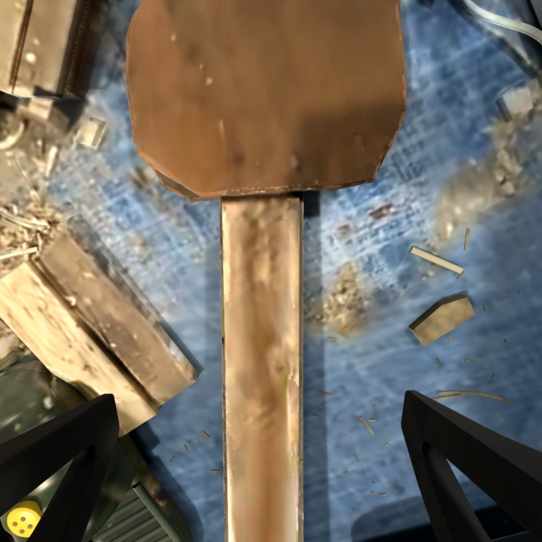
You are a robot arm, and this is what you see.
**How much further away from here is the small wooden block at pixel [432, 319] than the point at [484, 456]?
a: 25.0 cm
b: 51.2 cm
c: 5.9 cm
d: 12.2 cm**
a

**What's the z-distance of the short plank at pixel [62, 349] from the camera?
a: 44.9 cm
b: 31.3 cm**
b

**camera to the loose splint at pixel [454, 268] distance pls
a: 31.9 cm
b: 65.1 cm**
a

**Need depth of the brown plank at pixel [125, 309] from the camera.
a: 53.8 cm
b: 31.3 cm**
b

**Is the distance from the camera to the point at [505, 101] smaller than the distance from the camera to the point at [216, 57]?
a: Yes
b: No**
b

**Which is further into the scene, the point at [100, 409] or the point at [87, 73]?
a: the point at [87, 73]
b: the point at [100, 409]**
a

